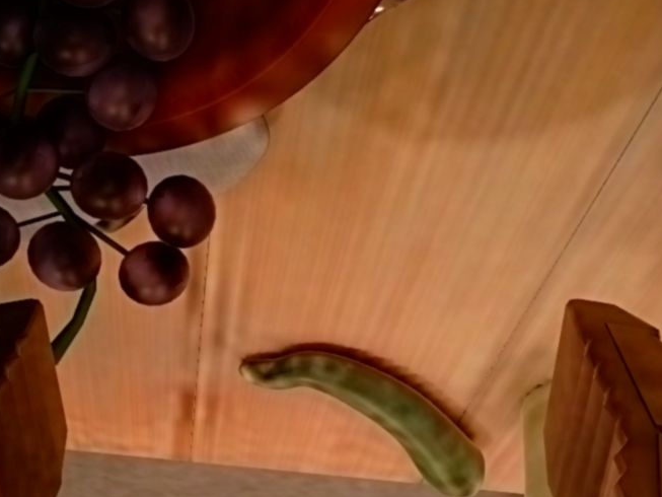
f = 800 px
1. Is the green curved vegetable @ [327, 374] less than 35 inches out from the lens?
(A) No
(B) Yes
B
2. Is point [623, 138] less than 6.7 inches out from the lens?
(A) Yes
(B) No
B
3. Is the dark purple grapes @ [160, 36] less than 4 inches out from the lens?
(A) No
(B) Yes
A
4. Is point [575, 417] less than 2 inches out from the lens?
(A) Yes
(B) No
B
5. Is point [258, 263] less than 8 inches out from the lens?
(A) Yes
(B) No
B
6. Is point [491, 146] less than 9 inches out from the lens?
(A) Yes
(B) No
B
